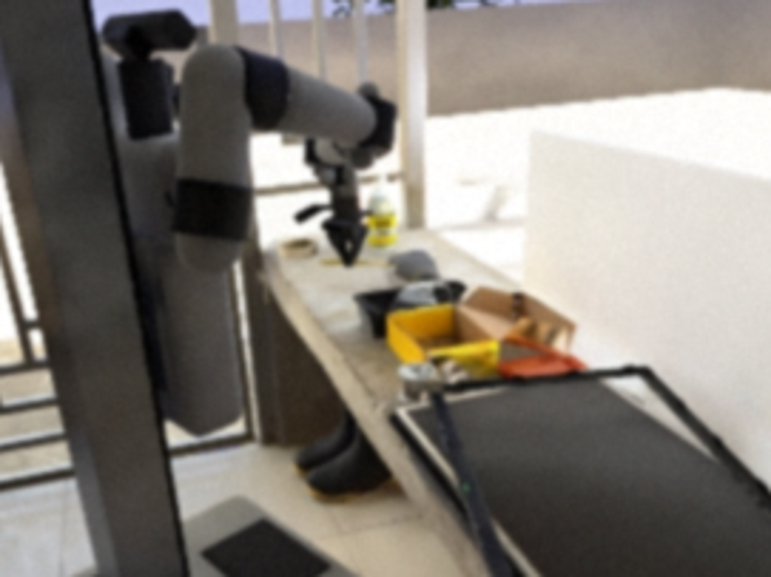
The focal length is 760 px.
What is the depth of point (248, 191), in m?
0.87
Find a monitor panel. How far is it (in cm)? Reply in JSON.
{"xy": [578, 461], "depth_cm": 82.9}
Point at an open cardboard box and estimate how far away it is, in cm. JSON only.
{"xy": [485, 311], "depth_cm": 131.0}
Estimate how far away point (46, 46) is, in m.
0.82
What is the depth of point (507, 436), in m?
0.89
